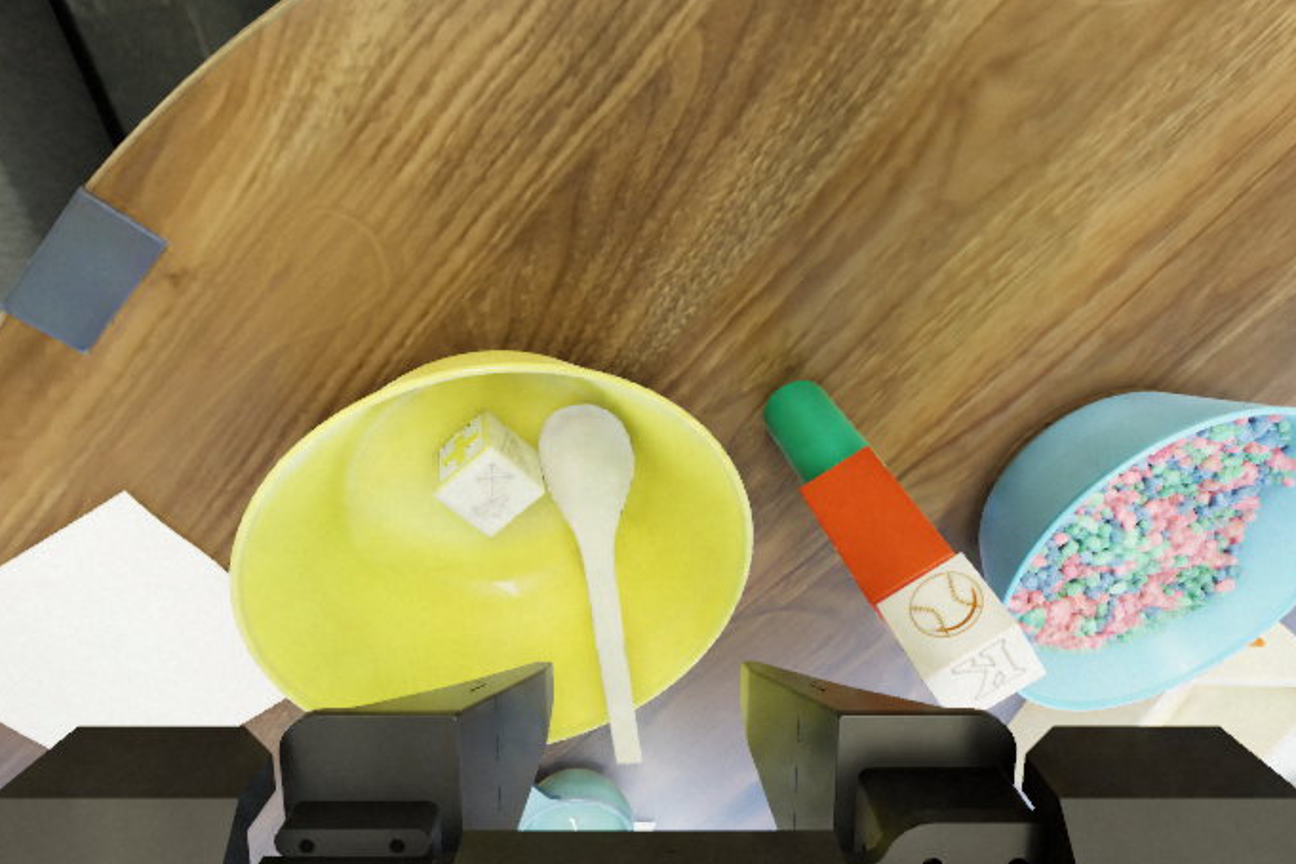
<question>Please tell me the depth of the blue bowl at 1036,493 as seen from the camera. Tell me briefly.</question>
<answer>From the viewpoint of this photo, the blue bowl at 1036,493 is 14 inches away.</answer>
